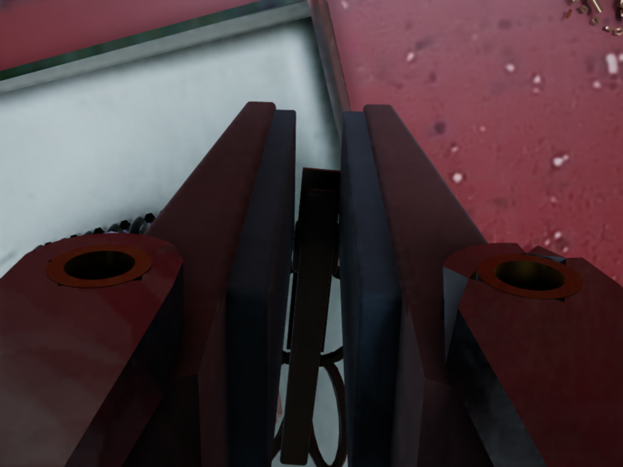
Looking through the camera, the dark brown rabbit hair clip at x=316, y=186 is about 11.1 centimeters away.
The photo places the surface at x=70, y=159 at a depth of 19.6 centimeters.
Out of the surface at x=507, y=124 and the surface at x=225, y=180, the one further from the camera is the surface at x=507, y=124.
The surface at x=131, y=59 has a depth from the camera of 18.5 centimeters.
